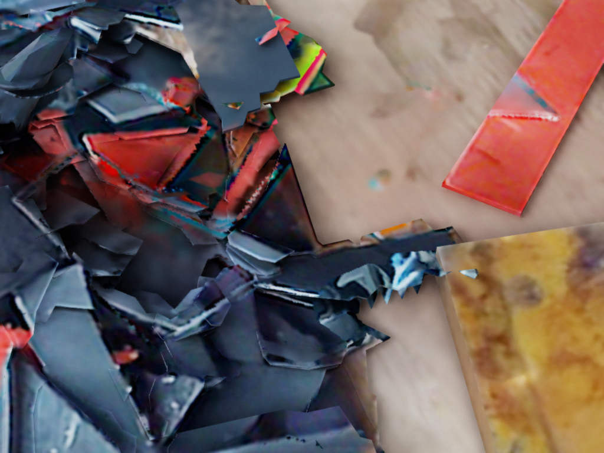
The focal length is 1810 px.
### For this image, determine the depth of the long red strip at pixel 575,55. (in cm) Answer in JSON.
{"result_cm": 56.0}

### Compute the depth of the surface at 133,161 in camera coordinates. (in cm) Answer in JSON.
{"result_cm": 52.1}

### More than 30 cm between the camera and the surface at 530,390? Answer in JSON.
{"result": true}

